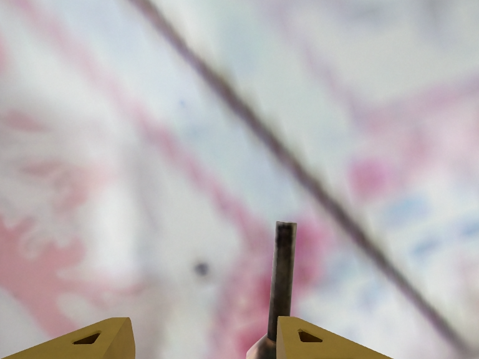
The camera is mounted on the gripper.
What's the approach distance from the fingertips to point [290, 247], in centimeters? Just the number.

5.0

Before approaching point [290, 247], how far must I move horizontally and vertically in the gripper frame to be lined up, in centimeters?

right: 2.8, down: 1.3

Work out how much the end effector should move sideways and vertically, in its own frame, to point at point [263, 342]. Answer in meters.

right: 0.018, down: 0.046

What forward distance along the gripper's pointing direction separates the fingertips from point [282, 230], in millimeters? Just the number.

53

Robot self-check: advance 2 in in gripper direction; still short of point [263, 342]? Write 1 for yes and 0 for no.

0

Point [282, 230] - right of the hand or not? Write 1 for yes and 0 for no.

1

